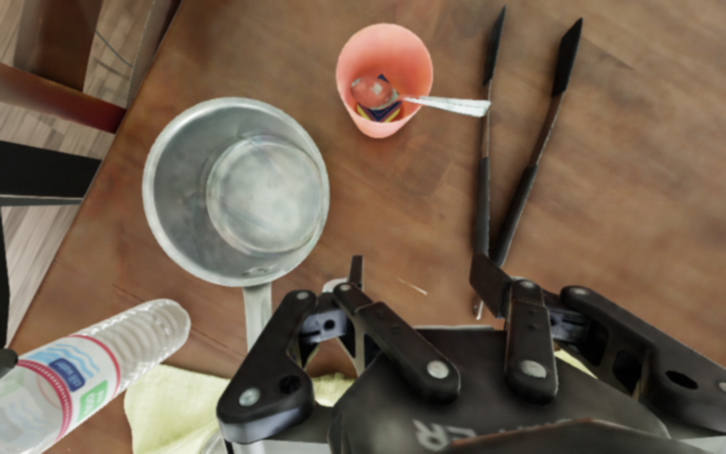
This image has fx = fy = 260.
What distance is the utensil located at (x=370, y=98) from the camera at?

About 245mm

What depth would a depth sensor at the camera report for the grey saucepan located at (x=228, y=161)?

About 290mm

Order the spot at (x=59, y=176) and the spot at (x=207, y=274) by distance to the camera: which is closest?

The spot at (x=207, y=274)

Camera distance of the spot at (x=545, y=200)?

About 299mm

